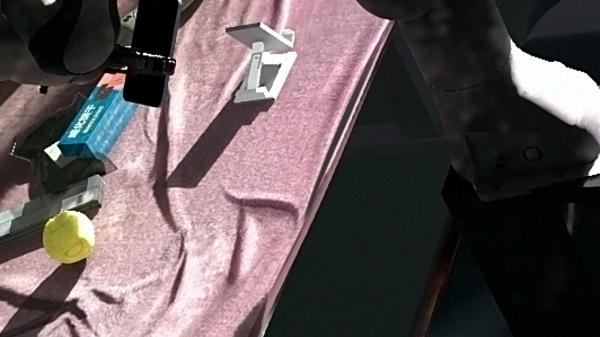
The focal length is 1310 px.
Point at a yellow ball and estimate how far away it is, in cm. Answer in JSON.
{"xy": [75, 240], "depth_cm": 173.2}
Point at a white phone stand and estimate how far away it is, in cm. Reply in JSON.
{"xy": [271, 72], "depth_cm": 194.2}
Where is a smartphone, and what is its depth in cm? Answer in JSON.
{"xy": [162, 29], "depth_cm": 172.8}
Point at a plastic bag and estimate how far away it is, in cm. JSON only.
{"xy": [50, 170], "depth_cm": 192.8}
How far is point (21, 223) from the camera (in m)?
1.86
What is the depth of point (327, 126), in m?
1.80
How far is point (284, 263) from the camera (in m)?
1.61
